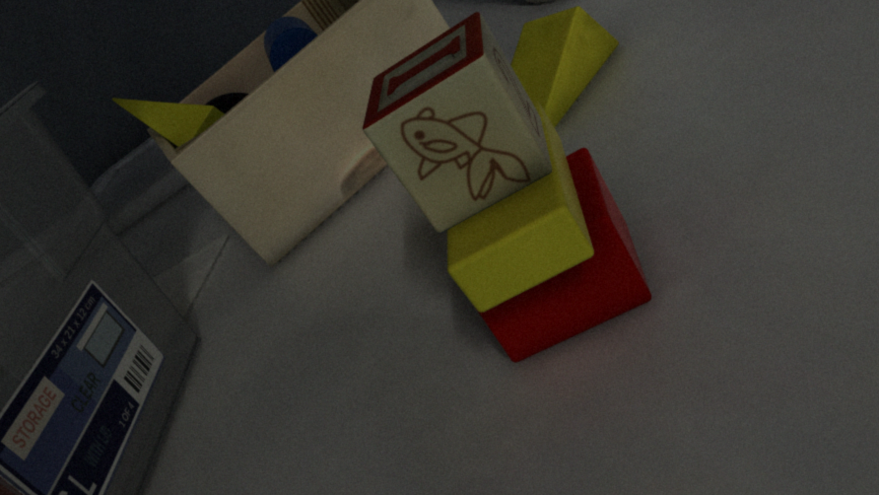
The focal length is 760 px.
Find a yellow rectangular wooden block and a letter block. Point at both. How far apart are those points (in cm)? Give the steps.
Yellow rectangular wooden block: pixel (500, 266), depth ≈ 15.9 cm
Letter block: pixel (465, 153), depth ≈ 16.1 cm
Difference in the image plane ≈ 2.5 cm
Depth difference = 16.1 - 15.9 = 0.2 cm
Straight-line distance = √(difference in the image plane² + depth difference²) = √(2.5² + 0.2²) = 2.5 cm
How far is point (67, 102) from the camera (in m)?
0.723
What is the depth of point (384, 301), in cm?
25.9
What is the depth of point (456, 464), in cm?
18.1
